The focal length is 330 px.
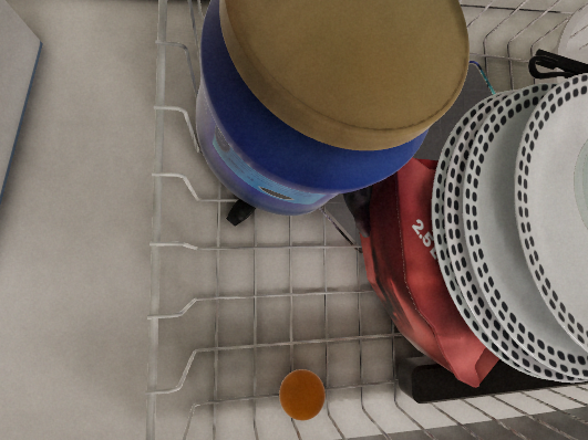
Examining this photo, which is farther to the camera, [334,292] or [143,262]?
[334,292]

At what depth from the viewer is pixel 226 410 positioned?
0.299 meters

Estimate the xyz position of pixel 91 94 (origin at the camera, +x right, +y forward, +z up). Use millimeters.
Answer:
(-185, 309, 114)

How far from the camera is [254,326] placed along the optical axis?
1.015ft

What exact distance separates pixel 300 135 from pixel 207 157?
0.130 metres

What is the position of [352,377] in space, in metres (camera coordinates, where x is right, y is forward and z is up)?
(0.058, 0.325, -0.156)

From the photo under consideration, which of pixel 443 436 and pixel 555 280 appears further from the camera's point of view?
pixel 443 436

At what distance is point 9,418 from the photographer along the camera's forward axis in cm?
26.6

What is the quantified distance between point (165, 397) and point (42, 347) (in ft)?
0.357

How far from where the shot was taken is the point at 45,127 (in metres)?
0.298

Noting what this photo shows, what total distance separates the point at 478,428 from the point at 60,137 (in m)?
0.460

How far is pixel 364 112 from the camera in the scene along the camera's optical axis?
0.176 metres

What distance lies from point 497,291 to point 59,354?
0.363 m

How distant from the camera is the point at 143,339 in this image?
292 millimetres

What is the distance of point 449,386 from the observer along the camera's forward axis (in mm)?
305

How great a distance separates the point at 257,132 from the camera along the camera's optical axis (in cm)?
20.0

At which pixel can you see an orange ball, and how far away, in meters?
(301,383), 0.275 meters
